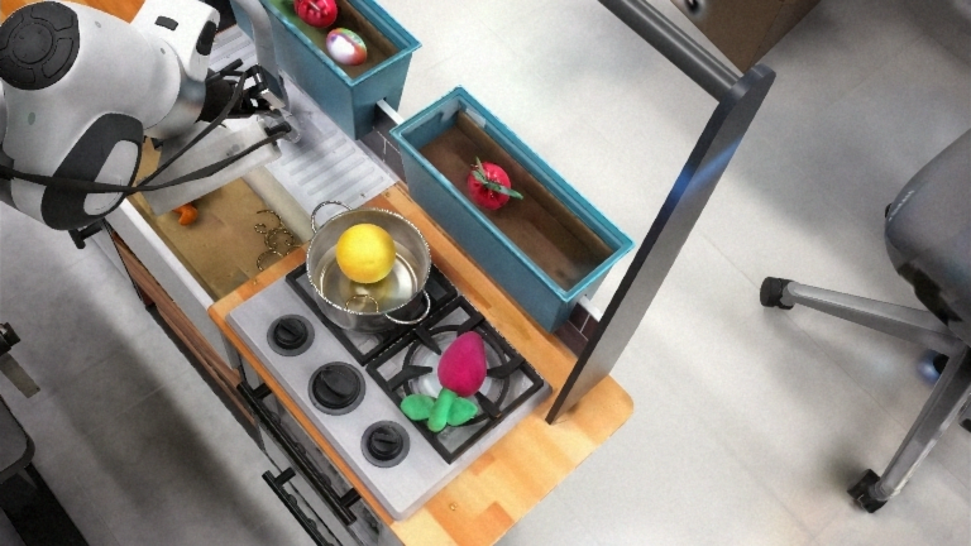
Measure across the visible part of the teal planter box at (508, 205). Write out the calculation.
Actual size ≈ 26.5 cm
Endpoints: (415, 113), (595, 291)
Size in pixels = √((595 - 415)² + (291 - 113)²) = 253 px
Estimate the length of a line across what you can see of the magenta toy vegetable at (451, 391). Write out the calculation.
Actual size ≈ 9.3 cm
Endpoints: (427, 421), (485, 352)
Size in pixels = √((485 - 427)² + (421 - 352)²) = 90 px
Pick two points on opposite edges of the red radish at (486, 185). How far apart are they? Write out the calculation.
Actual size ≈ 4.3 cm
Endpoints: (471, 196), (505, 172)
Size in pixels = √((505 - 471)² + (196 - 172)²) = 42 px
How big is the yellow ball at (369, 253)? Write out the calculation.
Actual size ≈ 6.3 cm
Endpoints: (336, 253), (395, 253)
Size in pixels = 395 - 336 = 59 px
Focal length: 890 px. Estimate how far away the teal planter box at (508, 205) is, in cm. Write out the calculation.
Distance from the camera = focal length × actual size / size in pixels = 890 × 26.5 / 253 = 93.2 cm
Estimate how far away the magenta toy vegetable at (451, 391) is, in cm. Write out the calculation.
Distance from the camera = focal length × actual size / size in pixels = 890 × 9.3 / 90 = 92.0 cm
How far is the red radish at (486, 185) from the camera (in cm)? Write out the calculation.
Distance from the camera = focal length × actual size / size in pixels = 890 × 4.3 / 42 = 91.1 cm
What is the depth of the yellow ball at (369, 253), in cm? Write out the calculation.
Distance from the camera = focal length × actual size / size in pixels = 890 × 6.3 / 59 = 95.0 cm
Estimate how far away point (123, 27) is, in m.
0.709
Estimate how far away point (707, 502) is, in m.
1.544
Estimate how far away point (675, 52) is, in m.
0.565
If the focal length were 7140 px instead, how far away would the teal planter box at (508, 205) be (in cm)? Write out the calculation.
Distance from the camera = focal length × actual size / size in pixels = 7140 × 26.5 / 253 = 747.9 cm
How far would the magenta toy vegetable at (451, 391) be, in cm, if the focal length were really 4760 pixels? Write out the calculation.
Distance from the camera = focal length × actual size / size in pixels = 4760 × 9.3 / 90 = 491.9 cm
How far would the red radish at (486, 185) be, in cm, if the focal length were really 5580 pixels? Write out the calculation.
Distance from the camera = focal length × actual size / size in pixels = 5580 × 4.3 / 42 = 571.3 cm
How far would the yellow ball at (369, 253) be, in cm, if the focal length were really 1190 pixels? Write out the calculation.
Distance from the camera = focal length × actual size / size in pixels = 1190 × 6.3 / 59 = 127.1 cm
